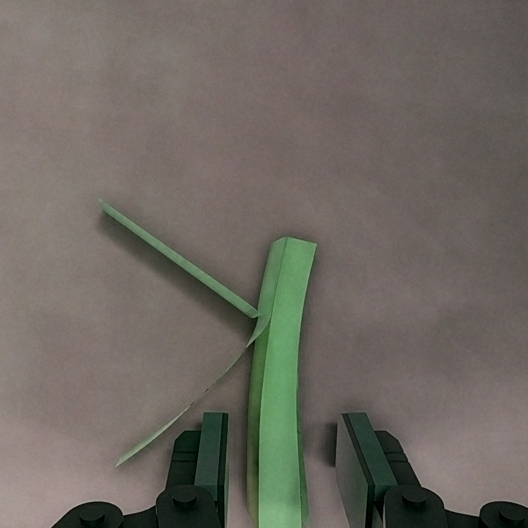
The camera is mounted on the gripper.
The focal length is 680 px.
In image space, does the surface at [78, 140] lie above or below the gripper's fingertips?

Above

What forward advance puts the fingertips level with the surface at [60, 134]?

4 centimeters

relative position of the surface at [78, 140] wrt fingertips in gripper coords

Left: 6 centimeters, up: 8 centimeters, forward: 4 centimeters

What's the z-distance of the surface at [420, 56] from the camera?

20 centimeters

